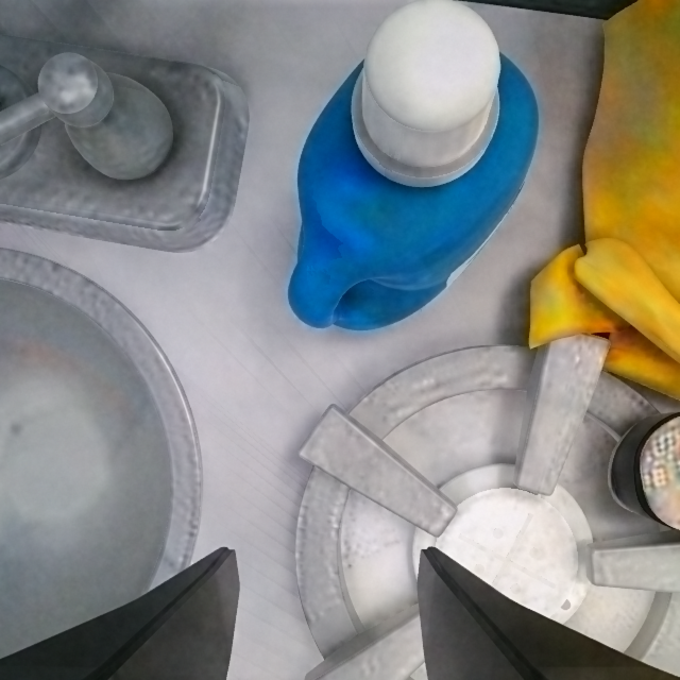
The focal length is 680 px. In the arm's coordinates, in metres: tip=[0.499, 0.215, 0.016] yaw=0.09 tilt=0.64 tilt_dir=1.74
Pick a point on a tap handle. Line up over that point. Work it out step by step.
Tap handle: pixel (89, 112)
Spot straight below the gripper: (348, 485)
Offset right in the picture ≈ -0.063 m
Offset up in the picture ≈ 0.099 m
Picture right, in the arm's axes = (cos(yaw), sin(yaw)) = (cos(0.09), sin(0.09)) = (0.996, 0.090)
Picture up, in the arm's axes = (-sin(yaw), cos(yaw)) = (-0.090, 0.996)
Move = offset right × picture right + offset up × picture up = -0.063 × (0.996, 0.090) + 0.099 × (-0.090, 0.996) = (-0.072, 0.093) m
New position = tip + move = (0.499, 0.215) + (-0.072, 0.093) = (0.427, 0.308) m
Length of the move = √((-0.072)² + 0.093²) = 0.118 m
Already lined up (within 0.02 m)? 0.118 ≥ 0.02, so no
